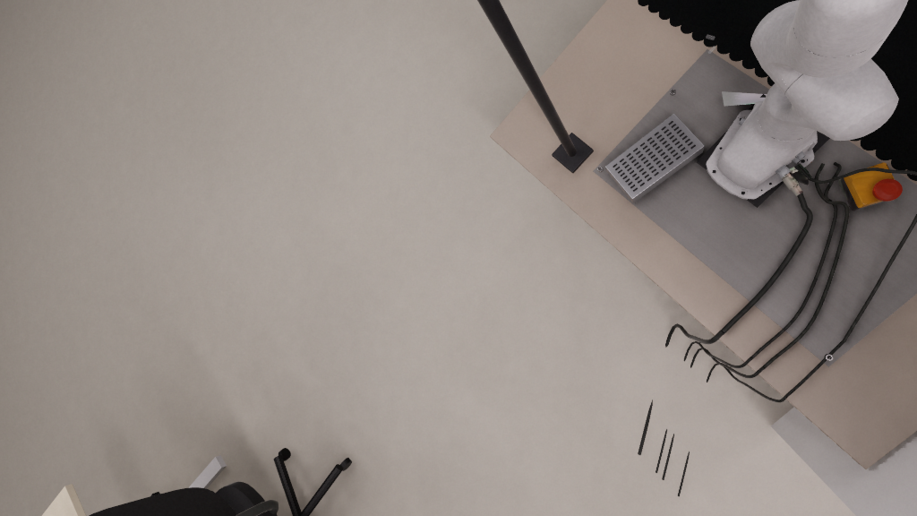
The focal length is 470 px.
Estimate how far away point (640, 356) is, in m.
1.787
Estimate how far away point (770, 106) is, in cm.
89.6
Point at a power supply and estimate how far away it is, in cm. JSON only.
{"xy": [661, 150], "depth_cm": 114.9}
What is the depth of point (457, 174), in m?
2.157
